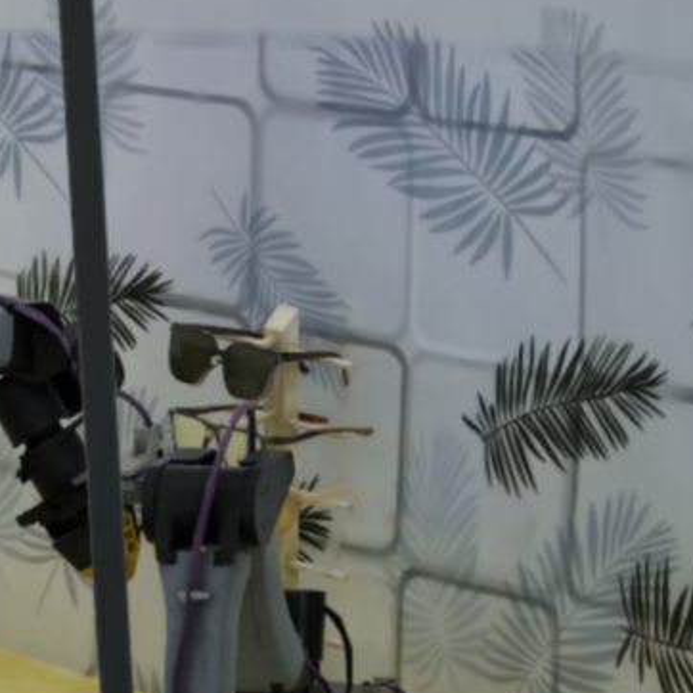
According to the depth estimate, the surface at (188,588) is 3.0 m from the camera.
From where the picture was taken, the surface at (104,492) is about 2.5 m away.
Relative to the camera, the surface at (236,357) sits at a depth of 3.4 m.
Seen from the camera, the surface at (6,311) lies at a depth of 3.4 m.
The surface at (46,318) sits 3.4 m from the camera.
